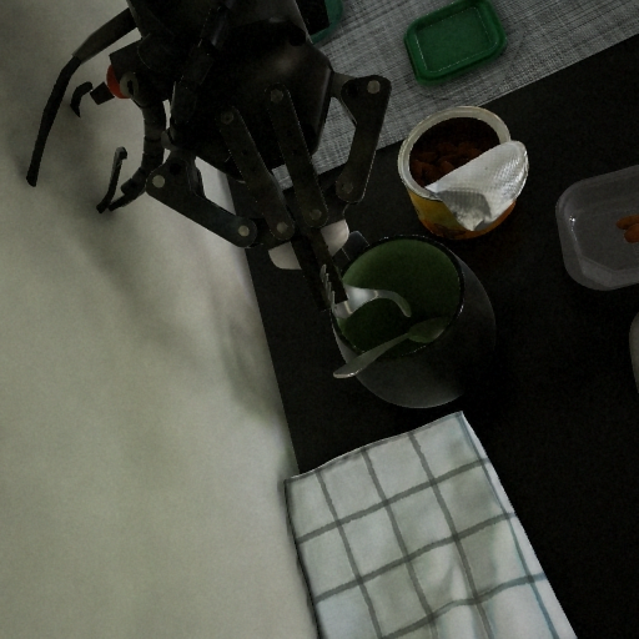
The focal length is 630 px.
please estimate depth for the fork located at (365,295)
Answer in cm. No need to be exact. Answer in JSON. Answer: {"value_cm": 35}
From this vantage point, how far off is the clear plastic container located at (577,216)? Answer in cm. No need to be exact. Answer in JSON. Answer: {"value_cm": 48}
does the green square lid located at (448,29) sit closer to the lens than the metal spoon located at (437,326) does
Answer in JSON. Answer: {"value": false}
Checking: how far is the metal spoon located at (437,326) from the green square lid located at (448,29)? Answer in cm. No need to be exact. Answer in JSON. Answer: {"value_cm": 32}
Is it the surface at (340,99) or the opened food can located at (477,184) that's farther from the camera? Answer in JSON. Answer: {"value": "opened food can located at (477,184)"}
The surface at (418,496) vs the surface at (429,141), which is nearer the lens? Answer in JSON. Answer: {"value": "surface at (418,496)"}
